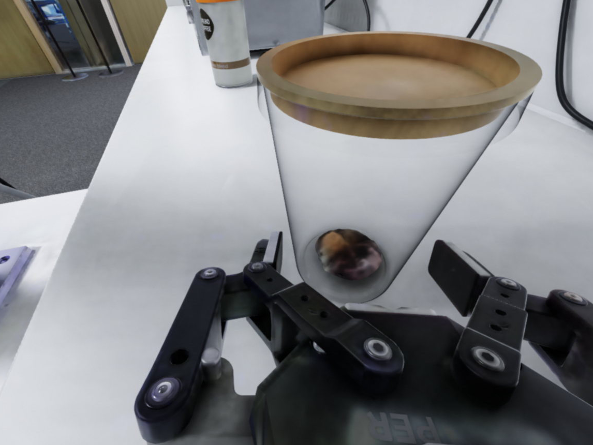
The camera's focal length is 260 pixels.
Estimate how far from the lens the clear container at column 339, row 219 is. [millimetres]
Around 109 millimetres
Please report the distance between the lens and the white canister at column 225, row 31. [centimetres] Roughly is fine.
Around 40 centimetres
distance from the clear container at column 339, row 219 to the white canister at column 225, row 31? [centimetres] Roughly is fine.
Around 44 centimetres
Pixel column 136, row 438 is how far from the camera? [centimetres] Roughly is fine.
Around 13 centimetres
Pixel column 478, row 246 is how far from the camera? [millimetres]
Around 208 millimetres
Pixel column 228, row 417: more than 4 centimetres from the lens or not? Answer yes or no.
Yes
